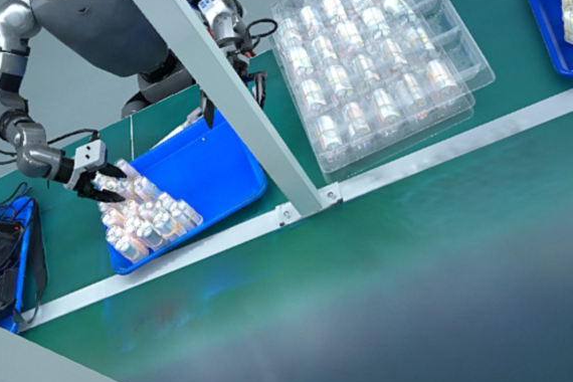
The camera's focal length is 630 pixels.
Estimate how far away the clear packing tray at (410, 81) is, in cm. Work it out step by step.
Real size ≈ 29.9 cm
Edge pixels: (291, 77), (454, 7)
Apparent size = √((454 − 291)² + (77 − 7)²) = 177 px
Depth = focal length × real size ÷ apparent size = 630 × 29.9 ÷ 177 = 106.4 cm
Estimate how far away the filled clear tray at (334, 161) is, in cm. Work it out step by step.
Real size ≈ 27.2 cm
Edge pixels: (319, 166), (475, 101)
Apparent size = √((475 − 319)² + (166 − 101)²) = 169 px
Depth = focal length × real size ÷ apparent size = 630 × 27.2 ÷ 169 = 101.4 cm
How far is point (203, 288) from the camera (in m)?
1.112
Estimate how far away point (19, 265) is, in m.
1.340
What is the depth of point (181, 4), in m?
0.730
